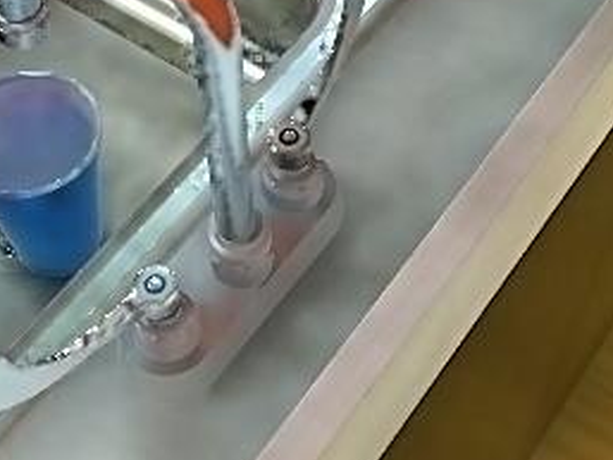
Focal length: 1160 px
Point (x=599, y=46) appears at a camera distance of 54.8 cm.
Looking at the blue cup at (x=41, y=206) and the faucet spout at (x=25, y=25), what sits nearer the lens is the faucet spout.
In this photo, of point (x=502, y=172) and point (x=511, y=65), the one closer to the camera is point (x=502, y=172).
